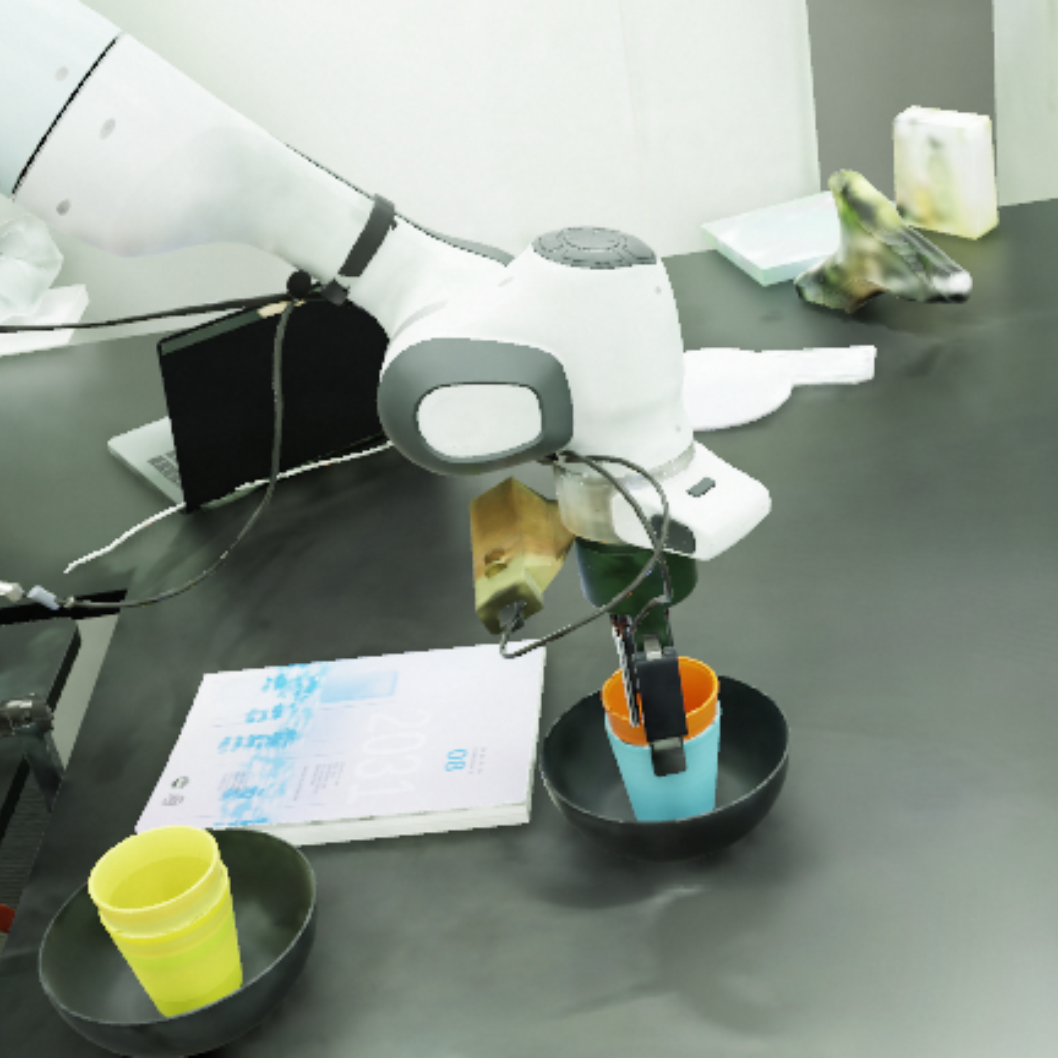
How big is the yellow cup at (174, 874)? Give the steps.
Real size ≈ 7.4 cm
Edges: (95, 901), (219, 859)
Size in the image = √((219 − 95)² + (901 − 859)²) = 131 px
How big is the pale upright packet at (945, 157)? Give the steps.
Real size ≈ 14.3 cm
Edges: (945, 110), (945, 232)
Size in the image = 232 − 110 = 122 px
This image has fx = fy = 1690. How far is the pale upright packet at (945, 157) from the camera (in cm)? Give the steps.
Distance = focal length × real size / size in the image = 1690 × 14.3 / 122 = 198.1 cm
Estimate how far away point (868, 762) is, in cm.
119.9
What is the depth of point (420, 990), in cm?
105.8
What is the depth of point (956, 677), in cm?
127.5
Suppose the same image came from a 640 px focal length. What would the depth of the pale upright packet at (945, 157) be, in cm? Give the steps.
Distance = focal length × real size / size in the image = 640 × 14.3 / 122 = 75.0 cm
